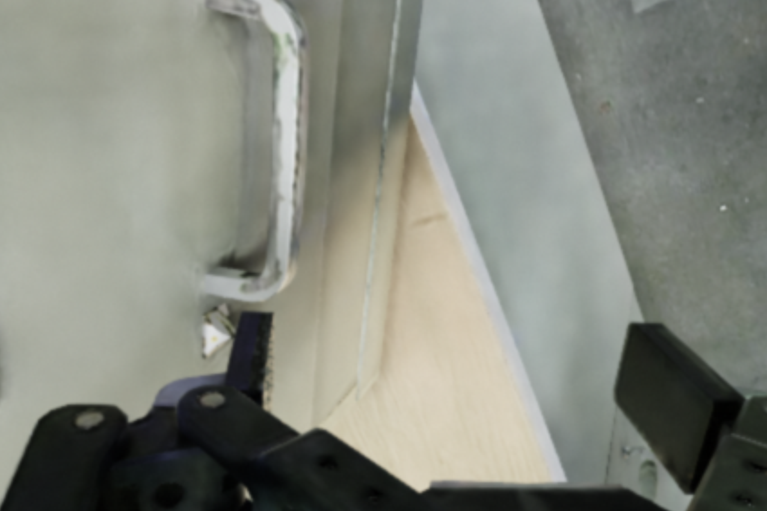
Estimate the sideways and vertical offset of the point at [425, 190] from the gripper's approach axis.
right 3.4 centimetres, down 2.6 centimetres
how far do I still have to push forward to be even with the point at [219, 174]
approx. 6.1 centimetres
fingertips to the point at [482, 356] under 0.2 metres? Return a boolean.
false
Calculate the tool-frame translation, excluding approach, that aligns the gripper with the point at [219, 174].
left 6.2 centimetres, up 2.7 centimetres
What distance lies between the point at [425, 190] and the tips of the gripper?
approx. 25.8 centimetres
